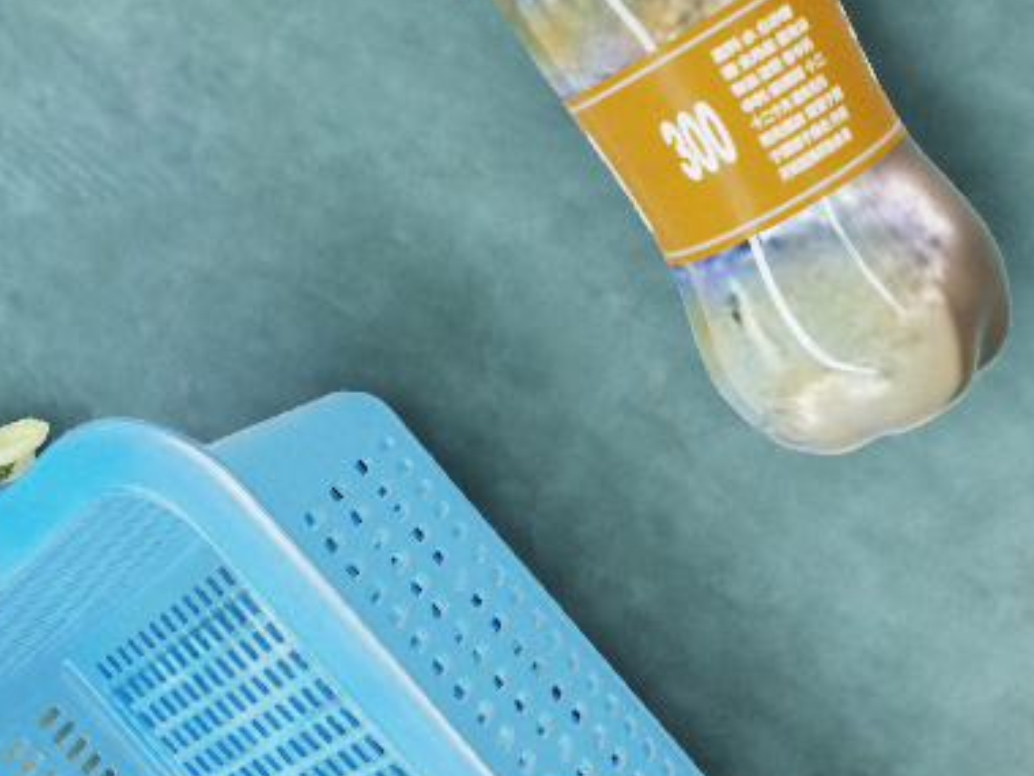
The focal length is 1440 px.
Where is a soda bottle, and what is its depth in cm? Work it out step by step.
Position in the image: (806, 254)
Endpoints: (606, 165), (851, 24)
Apparent span = √((851 - 606)² + (165 - 24)²) = 283 px
Real span ≈ 5.3 cm
Distance from the camera = focal length · real span / apparent span = 1440 · 5.3 / 283 = 27.0 cm
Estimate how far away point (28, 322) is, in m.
0.46
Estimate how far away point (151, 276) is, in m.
0.43
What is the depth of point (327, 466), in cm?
35.7
